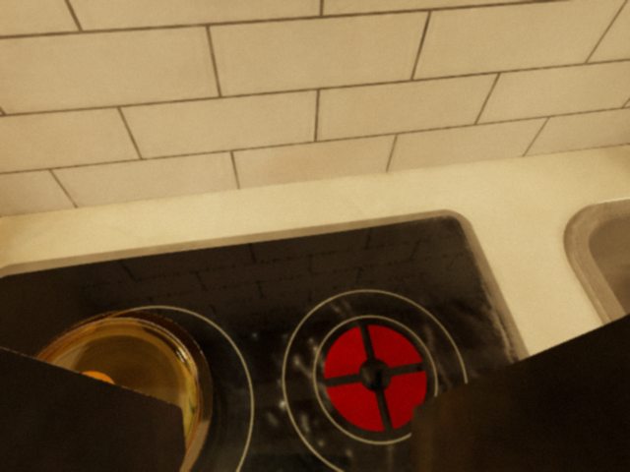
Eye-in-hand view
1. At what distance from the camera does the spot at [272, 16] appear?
Approximately 17.3 cm.
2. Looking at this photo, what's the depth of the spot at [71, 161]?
Approximately 22.2 cm.
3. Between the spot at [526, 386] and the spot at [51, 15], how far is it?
Approximately 19.7 cm.
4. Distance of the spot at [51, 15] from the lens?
Approximately 15.8 cm.
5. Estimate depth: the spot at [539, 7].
Approximately 19.1 cm.
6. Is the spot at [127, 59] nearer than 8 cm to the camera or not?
No.
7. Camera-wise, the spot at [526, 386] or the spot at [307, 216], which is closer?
The spot at [526, 386].
